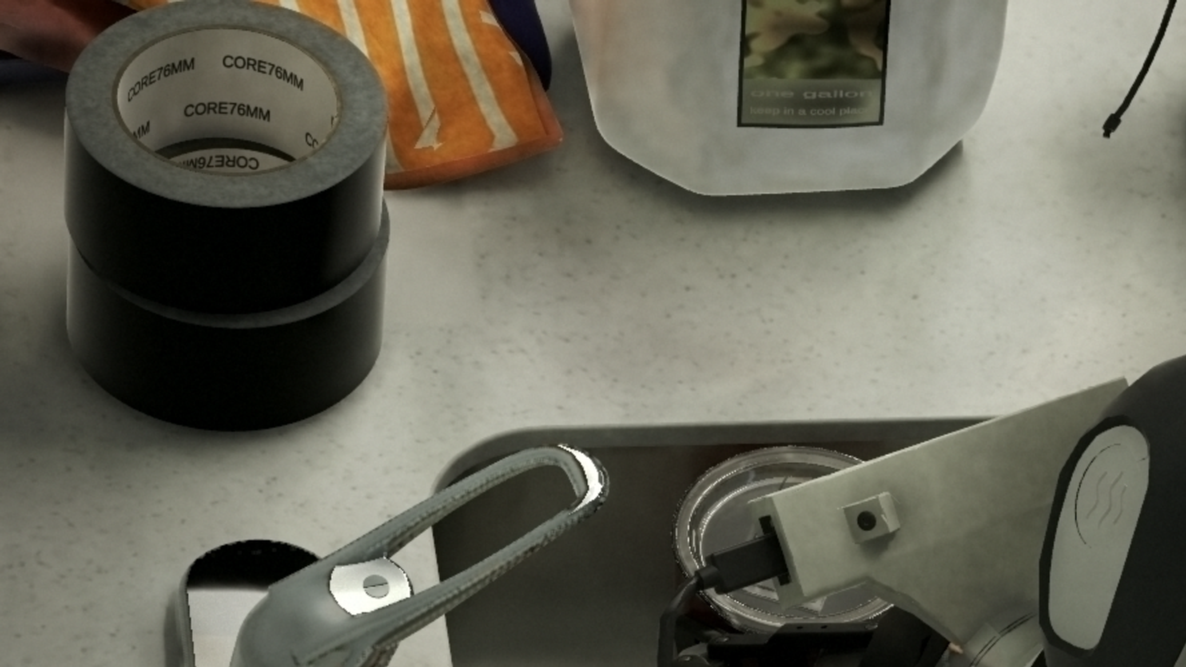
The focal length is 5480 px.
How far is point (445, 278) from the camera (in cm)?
199.4
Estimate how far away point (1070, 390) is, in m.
1.984
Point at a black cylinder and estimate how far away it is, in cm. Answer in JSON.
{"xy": [205, 348], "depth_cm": 189.5}
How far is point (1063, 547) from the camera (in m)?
1.662
